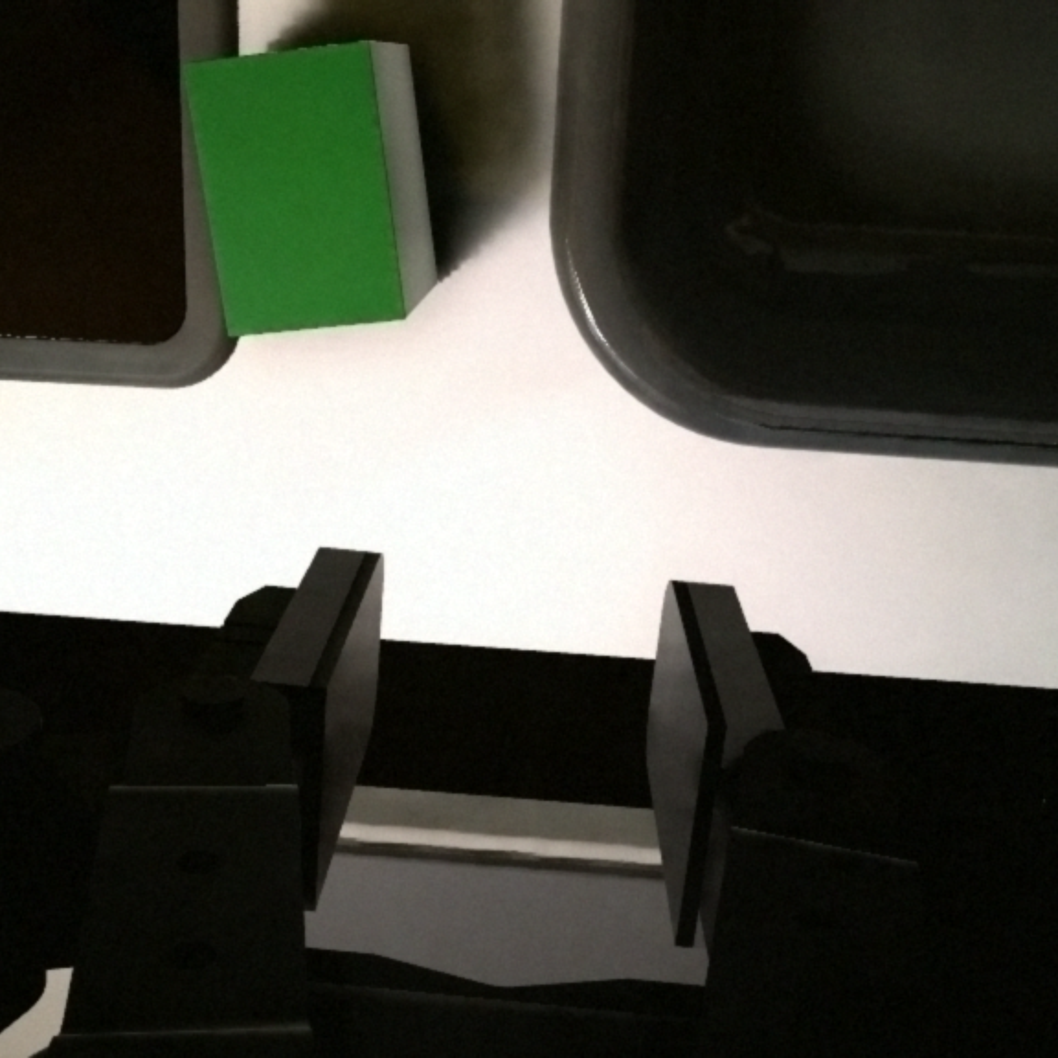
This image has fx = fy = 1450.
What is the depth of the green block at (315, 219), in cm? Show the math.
Real span ≈ 3.8 cm
Opposite edges: (295, 50), (329, 326)
Apparent span = sqrt((329 - 295)^2 + (326 - 50)^2) = 278 px
Distance = focal length * real span / apparent span = 1450 * 3.8 / 278 = 19.8 cm
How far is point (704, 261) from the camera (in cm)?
28.3
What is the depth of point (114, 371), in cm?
24.8
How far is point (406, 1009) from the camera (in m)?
0.084
